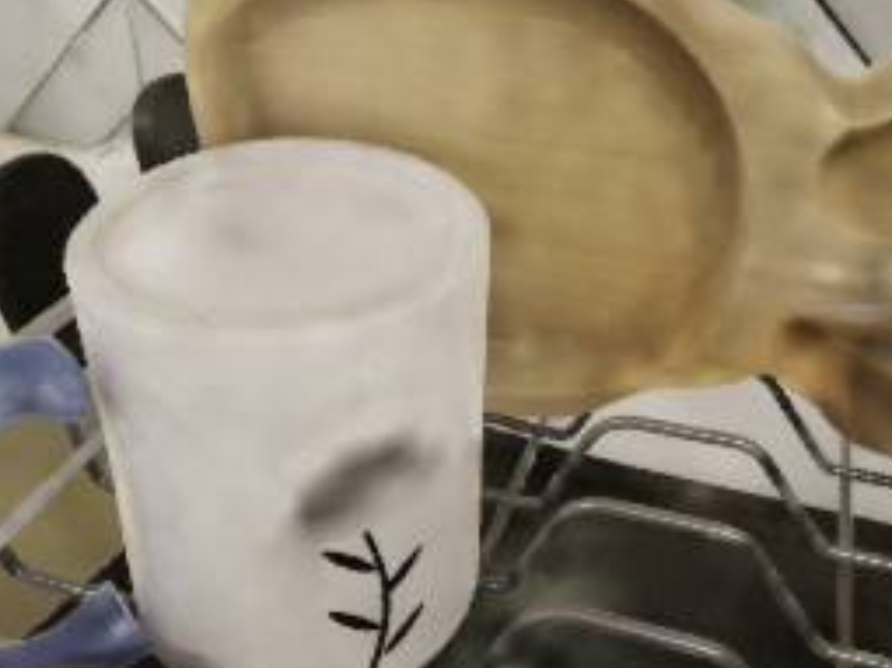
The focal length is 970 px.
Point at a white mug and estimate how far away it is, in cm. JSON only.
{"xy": [330, 361], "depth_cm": 16.6}
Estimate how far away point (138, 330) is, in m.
0.16
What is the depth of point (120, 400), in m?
0.17
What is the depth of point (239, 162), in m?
0.22
